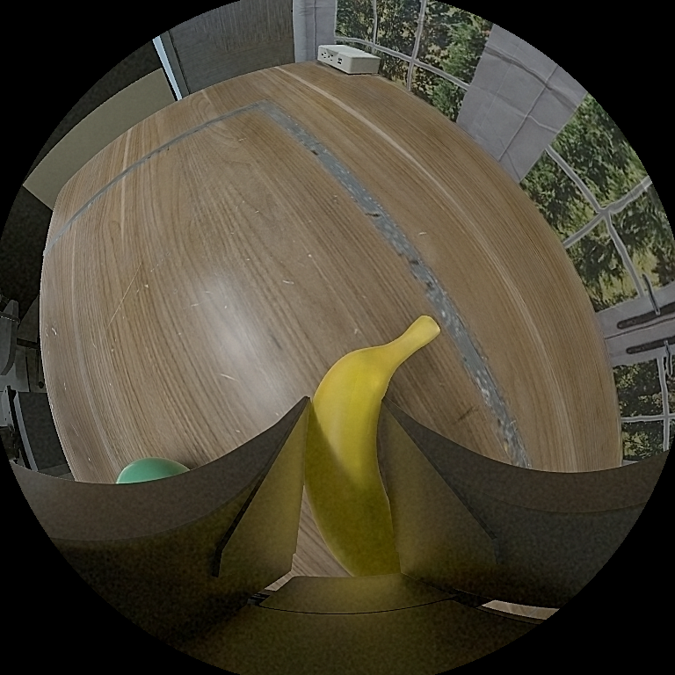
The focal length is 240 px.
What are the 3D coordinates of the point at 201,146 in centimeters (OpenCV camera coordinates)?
(-18.1, -25.5, 21.5)

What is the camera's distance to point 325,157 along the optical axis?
21.7cm

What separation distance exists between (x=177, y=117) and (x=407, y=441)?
0.545m

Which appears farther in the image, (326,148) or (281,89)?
(281,89)

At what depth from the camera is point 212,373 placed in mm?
171

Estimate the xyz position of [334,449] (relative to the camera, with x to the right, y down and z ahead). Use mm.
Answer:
(-1, 43, 86)

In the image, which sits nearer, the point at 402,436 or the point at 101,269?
the point at 402,436

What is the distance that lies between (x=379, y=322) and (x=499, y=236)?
18.7cm

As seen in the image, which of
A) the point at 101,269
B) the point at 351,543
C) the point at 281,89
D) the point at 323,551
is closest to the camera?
the point at 351,543

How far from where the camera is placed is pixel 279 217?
7.82 inches

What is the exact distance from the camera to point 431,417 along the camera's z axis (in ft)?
0.582

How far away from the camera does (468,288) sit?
7.87 inches

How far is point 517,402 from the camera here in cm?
18.5

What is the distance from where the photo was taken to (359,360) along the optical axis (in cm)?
10.5

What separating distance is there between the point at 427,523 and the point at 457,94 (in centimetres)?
49.7

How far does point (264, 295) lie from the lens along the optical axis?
18.5 cm

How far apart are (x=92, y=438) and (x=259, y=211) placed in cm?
29.9
